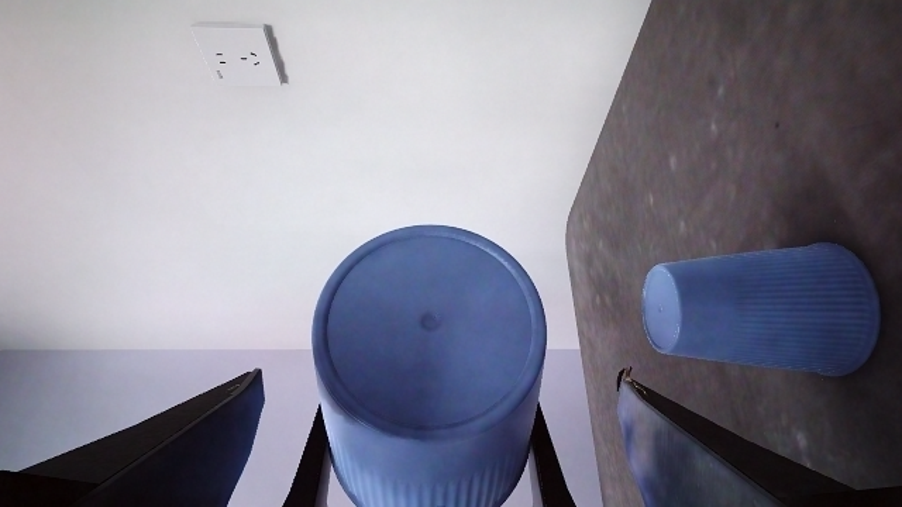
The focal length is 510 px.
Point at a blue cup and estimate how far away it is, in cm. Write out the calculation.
Location: (389, 317)
Edges: (314, 365), (543, 365)
Size in pixels = 543 - 314 = 229 px
Actual size: about 5.1 cm
Depth = focal length * actual size / size in pixels = 510 * 5.1 / 229 = 11.4 cm
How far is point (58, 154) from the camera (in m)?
0.805
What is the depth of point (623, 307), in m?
0.674
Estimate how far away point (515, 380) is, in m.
0.115
